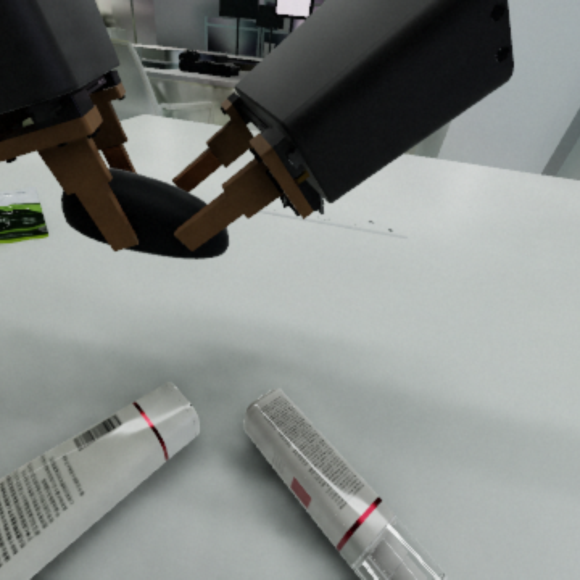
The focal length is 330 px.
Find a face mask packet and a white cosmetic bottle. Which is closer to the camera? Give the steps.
Face mask packet: pixel (4, 218), depth ≈ 40.4 cm
White cosmetic bottle: pixel (290, 456), depth ≈ 17.9 cm
Compare the depths: 17.9 < 40.4
Answer: white cosmetic bottle
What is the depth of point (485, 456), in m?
0.221
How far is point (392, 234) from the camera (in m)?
0.488
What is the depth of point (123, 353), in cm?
26.3
